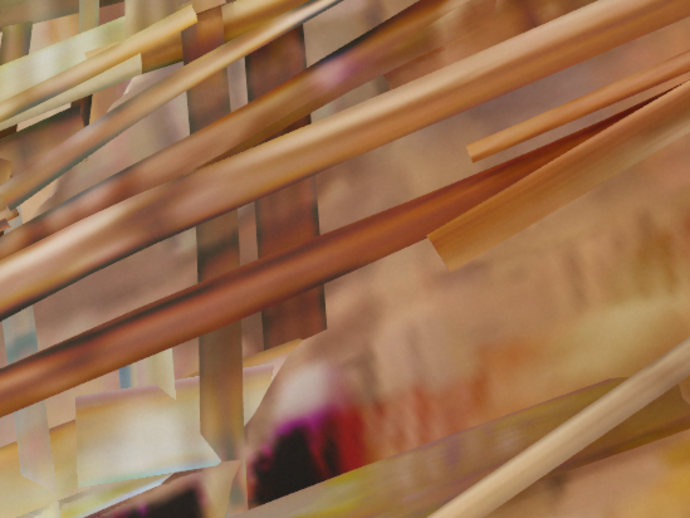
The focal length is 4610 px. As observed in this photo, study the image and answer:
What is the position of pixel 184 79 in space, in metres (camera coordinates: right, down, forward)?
(-0.031, -0.035, 0.892)

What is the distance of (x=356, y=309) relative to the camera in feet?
2.84

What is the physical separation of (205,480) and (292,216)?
0.210 ft

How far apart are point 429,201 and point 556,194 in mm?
37

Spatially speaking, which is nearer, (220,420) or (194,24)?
(220,420)

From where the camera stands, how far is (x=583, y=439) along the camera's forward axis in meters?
0.82

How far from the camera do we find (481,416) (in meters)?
0.84

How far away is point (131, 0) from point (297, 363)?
10.4cm

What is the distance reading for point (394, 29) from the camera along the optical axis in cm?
89.7

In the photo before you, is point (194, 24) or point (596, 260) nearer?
point (596, 260)

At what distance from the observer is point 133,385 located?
0.87 m

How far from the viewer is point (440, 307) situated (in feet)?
2.81

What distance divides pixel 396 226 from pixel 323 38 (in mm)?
65

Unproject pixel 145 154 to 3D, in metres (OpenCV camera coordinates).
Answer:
(-0.039, -0.021, 0.910)

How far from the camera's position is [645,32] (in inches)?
34.01

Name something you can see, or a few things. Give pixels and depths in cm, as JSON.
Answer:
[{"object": "pale reed strip", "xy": [590, 428], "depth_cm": 81.8}]

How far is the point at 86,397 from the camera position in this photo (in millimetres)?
867
